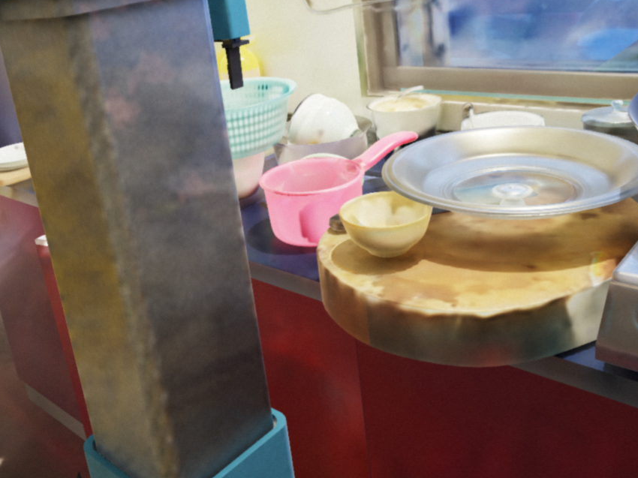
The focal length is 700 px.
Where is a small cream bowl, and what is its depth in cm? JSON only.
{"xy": [367, 213], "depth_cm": 93.9}
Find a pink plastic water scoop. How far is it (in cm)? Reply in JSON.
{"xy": [294, 208], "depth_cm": 108.9}
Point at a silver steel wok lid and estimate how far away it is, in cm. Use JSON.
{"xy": [450, 177], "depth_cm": 103.6}
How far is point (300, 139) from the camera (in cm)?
144.8
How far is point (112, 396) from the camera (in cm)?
58.0
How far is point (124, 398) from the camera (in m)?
0.564
